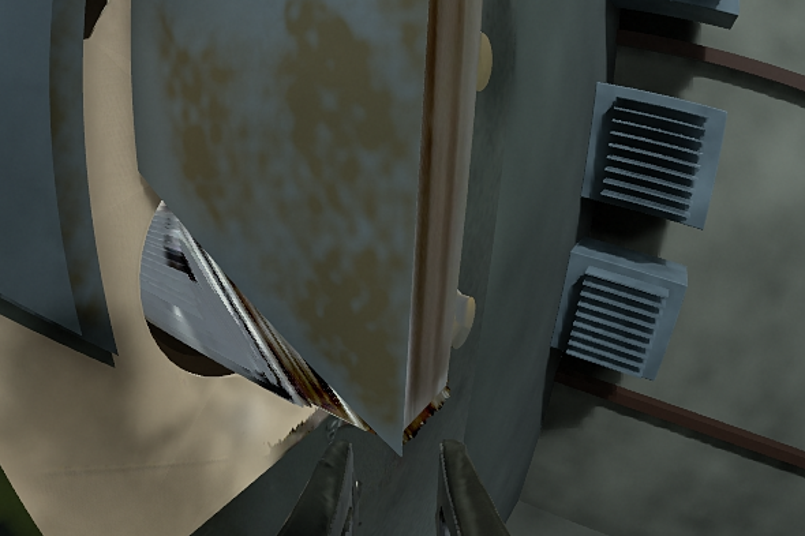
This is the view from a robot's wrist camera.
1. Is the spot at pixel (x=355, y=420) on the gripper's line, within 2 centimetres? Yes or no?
No.
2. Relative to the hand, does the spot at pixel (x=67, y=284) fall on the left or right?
Left.
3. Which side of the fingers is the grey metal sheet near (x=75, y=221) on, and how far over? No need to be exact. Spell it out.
Ten centimetres left.
